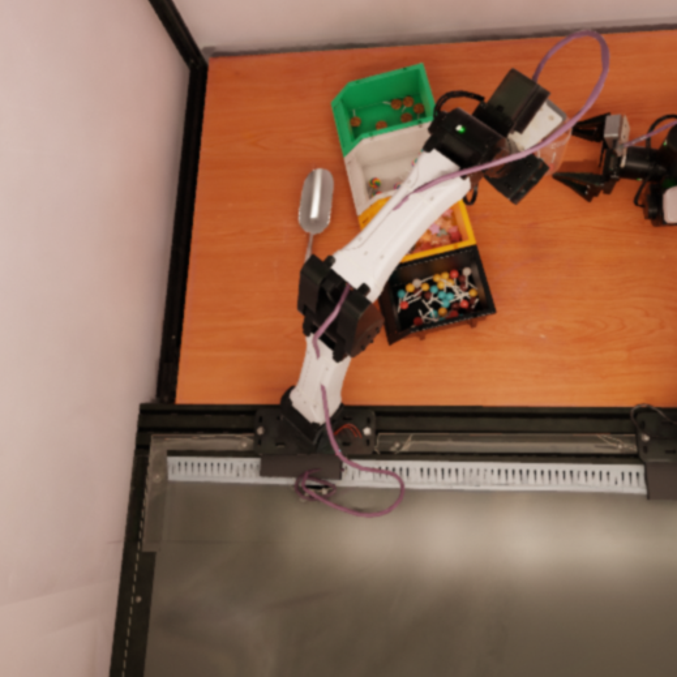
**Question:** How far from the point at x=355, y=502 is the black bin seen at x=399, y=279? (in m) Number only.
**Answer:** 0.377

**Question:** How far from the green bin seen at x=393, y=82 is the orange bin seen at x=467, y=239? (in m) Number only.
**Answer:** 0.340

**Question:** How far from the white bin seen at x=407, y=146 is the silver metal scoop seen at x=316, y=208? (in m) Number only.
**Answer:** 0.200

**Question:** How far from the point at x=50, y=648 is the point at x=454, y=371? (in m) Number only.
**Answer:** 0.713

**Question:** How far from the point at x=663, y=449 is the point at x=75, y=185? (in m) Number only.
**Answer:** 0.970

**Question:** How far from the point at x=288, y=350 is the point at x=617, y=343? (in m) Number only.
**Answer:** 0.551

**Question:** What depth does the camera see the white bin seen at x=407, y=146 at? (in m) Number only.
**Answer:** 1.251

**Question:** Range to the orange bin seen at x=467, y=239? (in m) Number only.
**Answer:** 1.160

